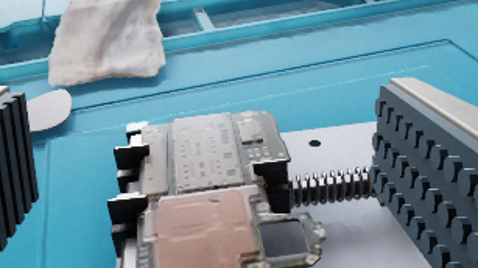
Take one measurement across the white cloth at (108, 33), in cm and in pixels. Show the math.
Actual size ≈ 4.8 cm
Endpoints: (56, 33), (161, 33)
Size in the image = 161 − 56 = 105 px
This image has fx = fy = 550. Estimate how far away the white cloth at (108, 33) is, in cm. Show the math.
Depth = focal length × actual size ÷ size in the image = 550 × 4.8 ÷ 105 = 25.1 cm
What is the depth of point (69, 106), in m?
0.214
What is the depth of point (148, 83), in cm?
23.1
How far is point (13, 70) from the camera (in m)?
0.243
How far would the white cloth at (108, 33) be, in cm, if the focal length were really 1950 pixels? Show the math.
Depth = focal length × actual size ÷ size in the image = 1950 × 4.8 ÷ 105 = 89.1 cm
